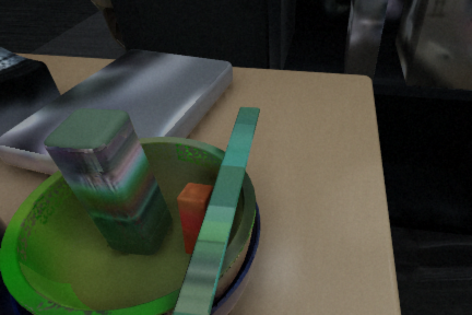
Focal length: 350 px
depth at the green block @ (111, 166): 190 millimeters
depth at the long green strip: 227 millimeters
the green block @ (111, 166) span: 103 millimeters
